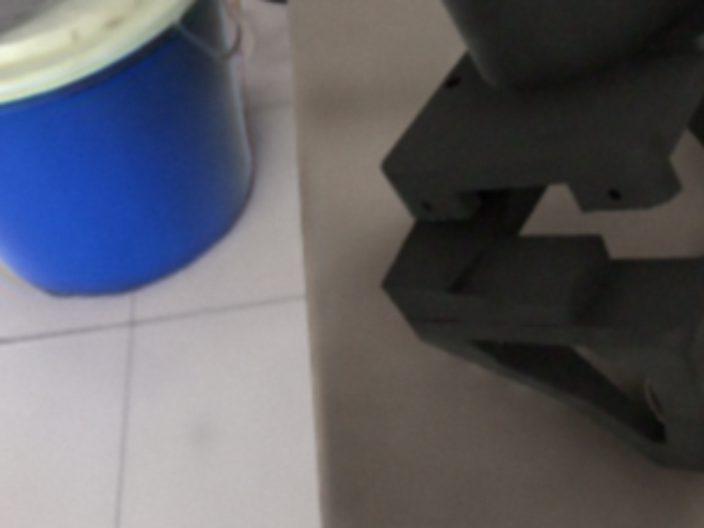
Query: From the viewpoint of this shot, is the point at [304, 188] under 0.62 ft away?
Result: No.
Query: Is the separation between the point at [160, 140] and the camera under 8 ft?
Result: Yes.
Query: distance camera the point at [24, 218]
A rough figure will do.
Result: 4 ft.
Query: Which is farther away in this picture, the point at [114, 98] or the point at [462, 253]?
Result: The point at [114, 98].
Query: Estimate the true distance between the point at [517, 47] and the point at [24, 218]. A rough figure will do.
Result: 4 ft.
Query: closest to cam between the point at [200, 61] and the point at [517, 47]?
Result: The point at [517, 47].
